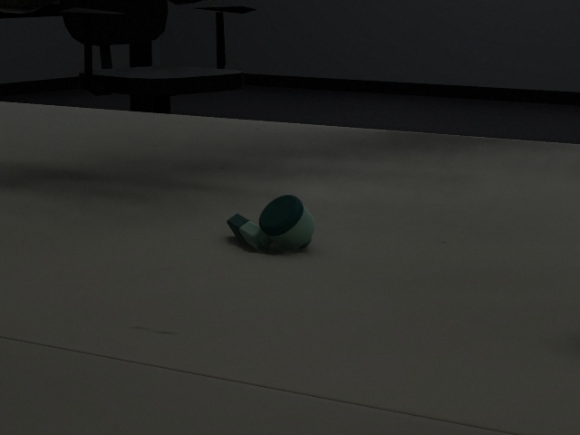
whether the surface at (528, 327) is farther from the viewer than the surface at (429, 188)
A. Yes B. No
B
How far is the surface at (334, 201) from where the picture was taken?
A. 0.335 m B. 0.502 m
B
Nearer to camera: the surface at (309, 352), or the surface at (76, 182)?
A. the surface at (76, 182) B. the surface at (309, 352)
B
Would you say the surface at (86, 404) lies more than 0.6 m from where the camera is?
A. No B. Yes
A
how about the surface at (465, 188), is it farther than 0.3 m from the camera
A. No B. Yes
B
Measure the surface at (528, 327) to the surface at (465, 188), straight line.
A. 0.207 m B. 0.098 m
A
